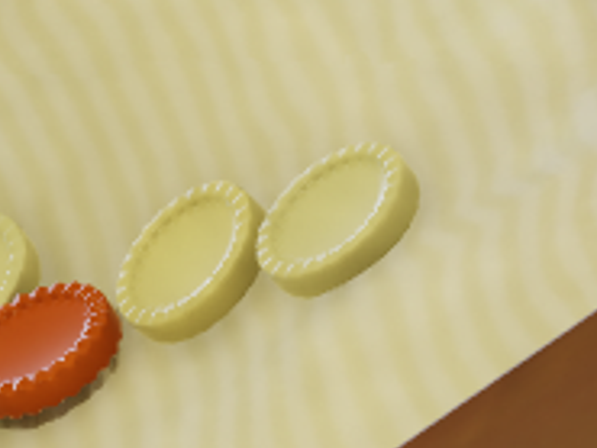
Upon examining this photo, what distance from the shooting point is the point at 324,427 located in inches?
30.17

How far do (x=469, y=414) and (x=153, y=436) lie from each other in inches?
7.95

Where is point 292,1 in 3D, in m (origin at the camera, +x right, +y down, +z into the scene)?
(-0.001, -0.043, 0.862)

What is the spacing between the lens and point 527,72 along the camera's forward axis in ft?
2.689

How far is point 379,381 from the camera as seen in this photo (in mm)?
767

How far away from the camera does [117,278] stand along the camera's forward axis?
84.3 centimetres

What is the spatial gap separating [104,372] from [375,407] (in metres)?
0.078

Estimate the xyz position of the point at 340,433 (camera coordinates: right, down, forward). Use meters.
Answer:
(0.007, 0.036, 0.763)

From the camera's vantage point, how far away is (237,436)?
2.554 ft

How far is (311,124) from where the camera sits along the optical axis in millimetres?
837

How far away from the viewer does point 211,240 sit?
0.821 m

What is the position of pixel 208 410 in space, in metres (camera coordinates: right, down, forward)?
(-0.016, 0.033, 0.794)

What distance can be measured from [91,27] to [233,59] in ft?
0.131

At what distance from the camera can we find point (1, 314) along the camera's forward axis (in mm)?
840

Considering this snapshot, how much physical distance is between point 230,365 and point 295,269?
2.2 cm

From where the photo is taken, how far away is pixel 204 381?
31.75 inches
